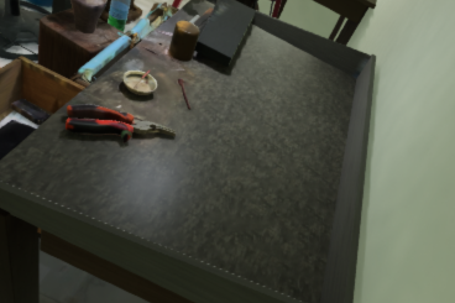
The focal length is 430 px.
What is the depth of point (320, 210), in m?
0.83
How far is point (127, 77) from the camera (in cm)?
86.6
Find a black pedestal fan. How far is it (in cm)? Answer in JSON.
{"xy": [14, 16], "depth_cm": 186.3}
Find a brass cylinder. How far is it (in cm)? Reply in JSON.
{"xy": [183, 31], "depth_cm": 94.4}
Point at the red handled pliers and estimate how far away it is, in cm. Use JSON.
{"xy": [97, 115], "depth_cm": 75.4}
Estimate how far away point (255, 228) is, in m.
0.74
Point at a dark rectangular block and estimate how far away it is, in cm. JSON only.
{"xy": [231, 14], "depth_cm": 115.3}
